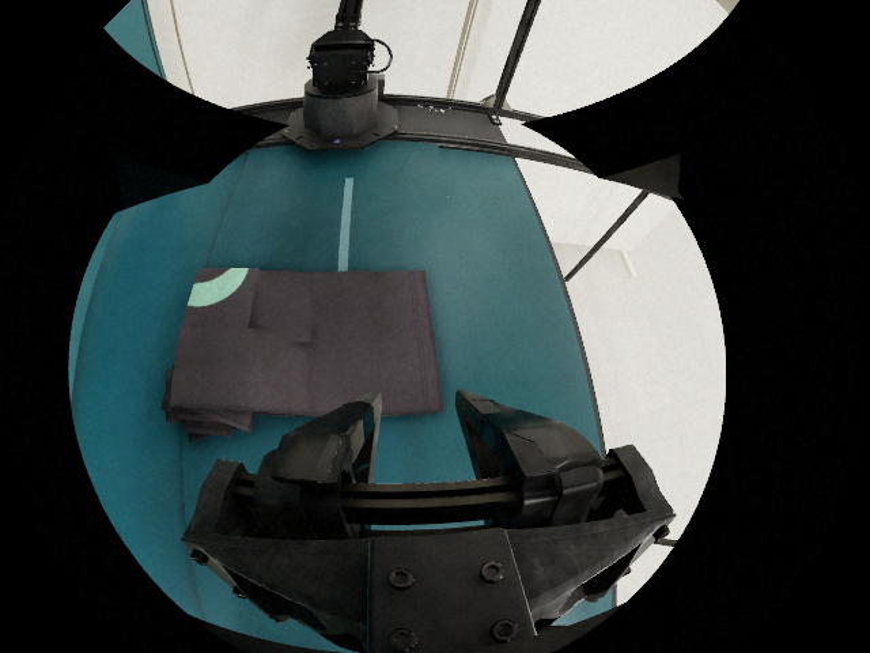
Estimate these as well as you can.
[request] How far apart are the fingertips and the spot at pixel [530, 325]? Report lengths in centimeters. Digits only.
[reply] 23.9
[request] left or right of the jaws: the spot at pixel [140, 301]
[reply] left
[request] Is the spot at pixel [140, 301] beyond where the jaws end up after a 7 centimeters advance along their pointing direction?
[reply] Yes
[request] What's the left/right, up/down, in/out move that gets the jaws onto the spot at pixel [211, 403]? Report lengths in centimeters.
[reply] 19.3 left, 5.2 down, 5.8 forward
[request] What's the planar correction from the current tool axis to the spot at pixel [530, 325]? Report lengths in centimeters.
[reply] 14.0 right, 3.9 down
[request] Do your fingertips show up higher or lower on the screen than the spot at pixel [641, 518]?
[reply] Higher
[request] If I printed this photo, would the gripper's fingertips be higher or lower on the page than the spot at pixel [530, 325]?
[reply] Lower
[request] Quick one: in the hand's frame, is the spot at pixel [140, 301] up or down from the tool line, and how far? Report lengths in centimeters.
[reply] 2.2 up
